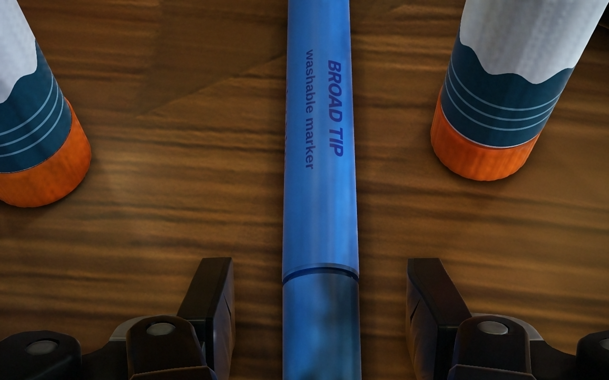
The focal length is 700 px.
[request] What's the range from the camera to the glue stick at (535, 44)?
[reply] Roughly 5.5 inches.
[request] the depth at the spot at (238, 179)?
[reply] 7.4 inches from the camera.
[request] Which has more distance from the camera: the spot at (512, 338) or the blue marker at (324, 87)?
[reply] The blue marker at (324, 87).
[request] What is the distance between the camera and the spot at (146, 214)?
[reply] Its depth is about 7.2 inches.
[request] Which of the spot at (183, 119) and the spot at (475, 322) is at the front, depth-wise?
[reply] The spot at (475, 322) is closer.
